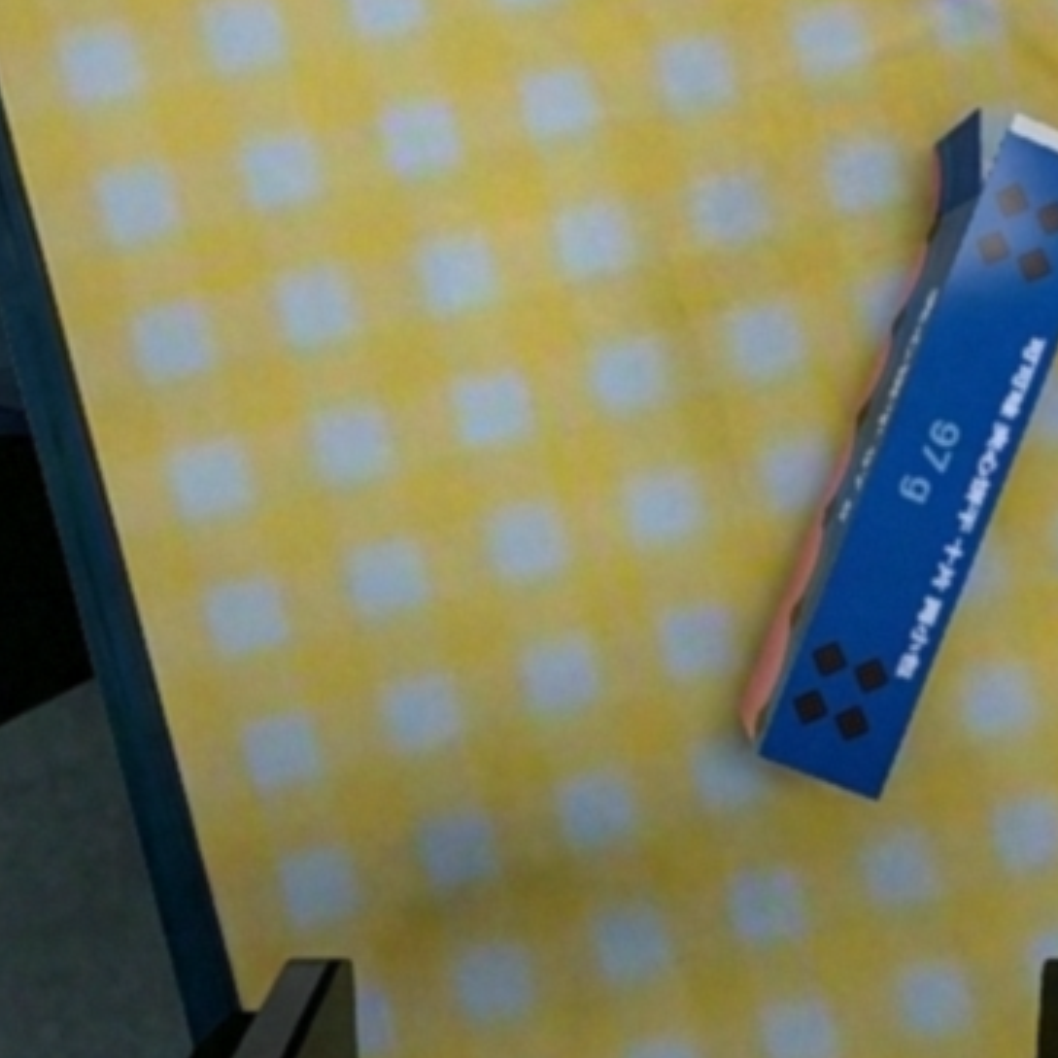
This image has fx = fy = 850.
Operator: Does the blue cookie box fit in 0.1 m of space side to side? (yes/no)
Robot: Yes.
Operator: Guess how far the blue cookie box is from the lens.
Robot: ~0.302 m.
